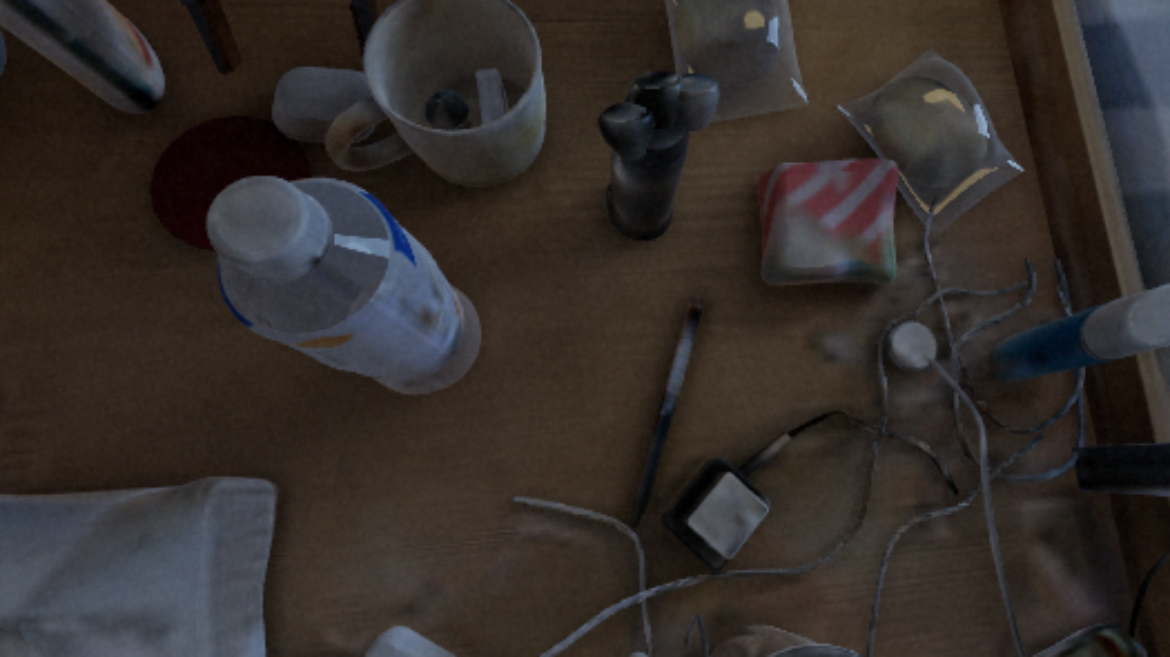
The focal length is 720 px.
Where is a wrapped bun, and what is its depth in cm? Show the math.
Location: (948, 163)
Endpoints: (892, 78), (981, 200)
Size in the image = sqrt((981 - 892)^2 + (200 - 78)^2) = 151 px
Actual size ≈ 9.6 cm
Depth = focal length * actual size / size in the image = 720 * 9.6 / 151 = 45.8 cm
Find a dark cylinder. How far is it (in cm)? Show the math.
Location: (647, 217)
Endpoints: (610, 168), (677, 184)
Size in the image = sqrt((677 - 610)^2 + (184 - 168)^2) = 69 px
Actual size ≈ 3.5 cm
Depth = focal length * actual size / size in the image = 720 * 3.5 / 69 = 36.5 cm
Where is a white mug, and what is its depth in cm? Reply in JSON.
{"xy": [440, 18], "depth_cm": 39.0}
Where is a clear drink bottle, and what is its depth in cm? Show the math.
Location: (366, 288)
Endpoints: (303, 353), (415, 238)
Size in the image = sqrt((415 - 303)^2 + (353 - 238)^2) = 161 px
Actual size ≈ 5.7 cm
Depth = focal length * actual size / size in the image = 720 * 5.7 / 161 = 25.5 cm
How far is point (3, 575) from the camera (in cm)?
29.7
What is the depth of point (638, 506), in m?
0.385
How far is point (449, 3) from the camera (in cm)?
38.1
